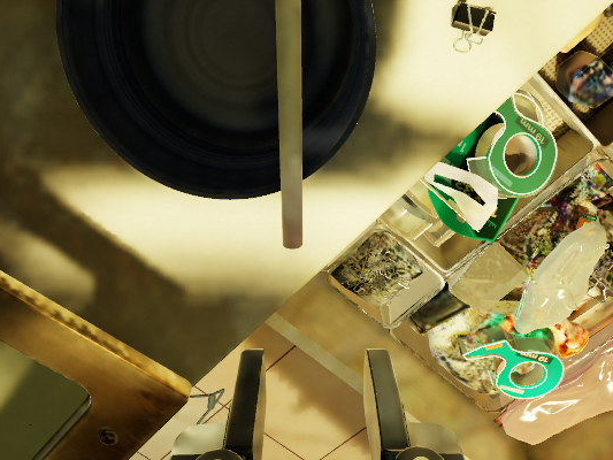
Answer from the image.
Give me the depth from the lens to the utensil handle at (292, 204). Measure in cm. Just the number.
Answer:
19.4
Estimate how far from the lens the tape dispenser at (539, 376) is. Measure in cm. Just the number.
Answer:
47.0
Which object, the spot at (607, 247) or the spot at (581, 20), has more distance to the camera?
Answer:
spot at (607, 247)
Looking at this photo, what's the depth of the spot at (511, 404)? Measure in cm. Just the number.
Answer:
49.5
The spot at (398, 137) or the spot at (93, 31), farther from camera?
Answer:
spot at (398, 137)
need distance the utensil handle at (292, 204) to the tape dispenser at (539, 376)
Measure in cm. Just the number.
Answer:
37.5
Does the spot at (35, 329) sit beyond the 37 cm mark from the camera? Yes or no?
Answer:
No.
